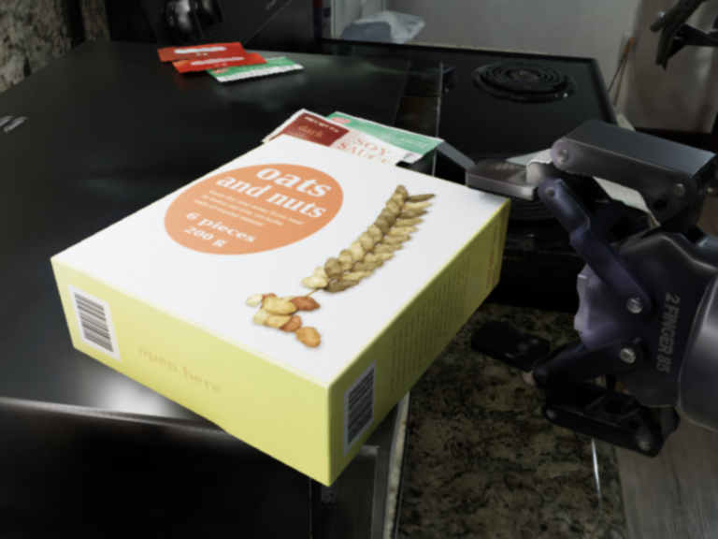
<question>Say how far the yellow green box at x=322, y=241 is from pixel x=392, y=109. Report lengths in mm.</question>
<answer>279mm.</answer>
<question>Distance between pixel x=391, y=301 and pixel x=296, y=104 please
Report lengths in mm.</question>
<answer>327mm.</answer>
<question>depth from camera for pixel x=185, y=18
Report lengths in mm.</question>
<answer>784mm.</answer>
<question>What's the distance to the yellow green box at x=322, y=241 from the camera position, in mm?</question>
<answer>298mm.</answer>
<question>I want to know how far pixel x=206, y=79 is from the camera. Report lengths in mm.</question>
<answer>597mm.</answer>
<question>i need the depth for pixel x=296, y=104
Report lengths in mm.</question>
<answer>554mm.</answer>
